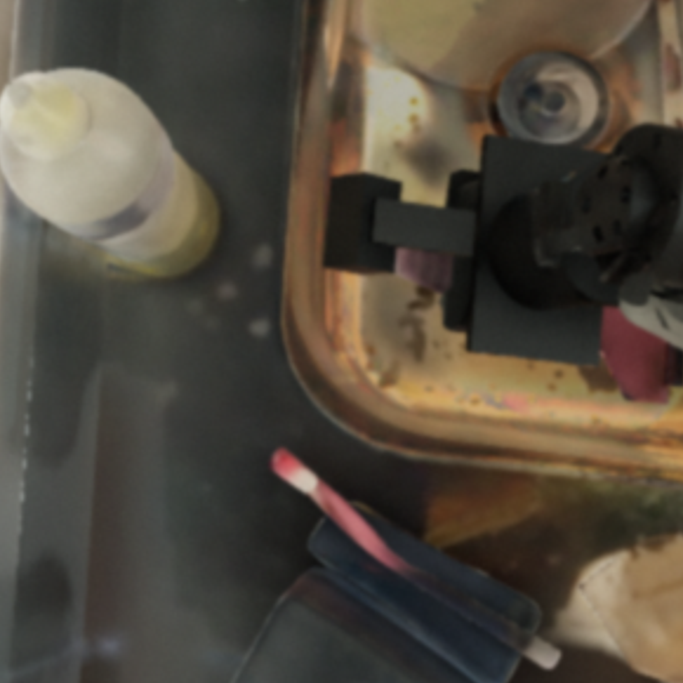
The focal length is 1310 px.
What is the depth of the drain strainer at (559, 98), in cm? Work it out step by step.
Physical span ~ 6.7 cm
Endpoints: (499, 89), (609, 106)
Span in the image = sqrt((609 - 499)**2 + (106 - 89)**2) = 111 px
Depth = focal length * physical span / span in the image = 1310 * 6.7 / 111 = 79.1 cm
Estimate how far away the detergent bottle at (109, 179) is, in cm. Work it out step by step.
Physical span ~ 5.6 cm
Endpoints: (61, 228), (162, 127)
Span in the image = sqrt((162 - 61)**2 + (228 - 127)**2) = 143 px
Depth = focal length * physical span / span in the image = 1310 * 5.6 / 143 = 51.3 cm
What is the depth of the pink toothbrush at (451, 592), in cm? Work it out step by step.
Physical span ~ 15.5 cm
Endpoints: (271, 459), (553, 667)
Span in the image = sqrt((553 - 271)**2 + (667 - 459)**2) = 350 px
Depth = focal length * physical span / span in the image = 1310 * 15.5 / 350 = 58.0 cm
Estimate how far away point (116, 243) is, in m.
0.566
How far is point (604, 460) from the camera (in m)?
0.662
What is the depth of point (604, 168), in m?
0.498
